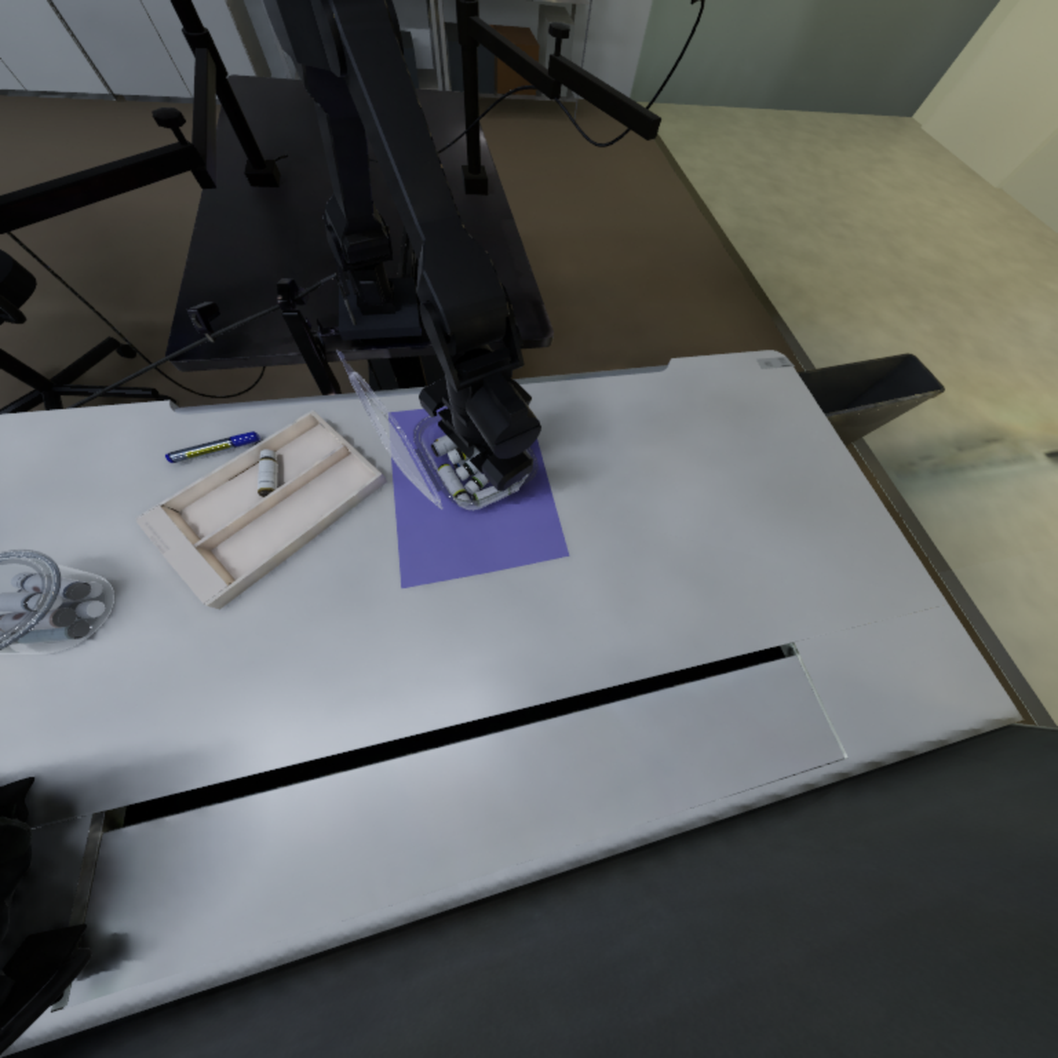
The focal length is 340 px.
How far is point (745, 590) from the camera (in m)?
0.545
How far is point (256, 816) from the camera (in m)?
0.387
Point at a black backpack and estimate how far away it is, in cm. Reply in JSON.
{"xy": [40, 962], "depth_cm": 31.1}
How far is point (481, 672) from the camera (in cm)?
46.4
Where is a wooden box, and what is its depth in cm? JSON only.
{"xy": [219, 546], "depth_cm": 49.5}
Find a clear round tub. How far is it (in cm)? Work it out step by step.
Location: (79, 601)
Edge pixels: (54, 652), (63, 564)
Apparent span = √((63 − 54)² + (652 − 564)²) = 88 px
Actual span ≈ 11.0 cm
Depth = focal length × actual span ÷ apparent span = 340 × 11.0 ÷ 88 = 42.5 cm
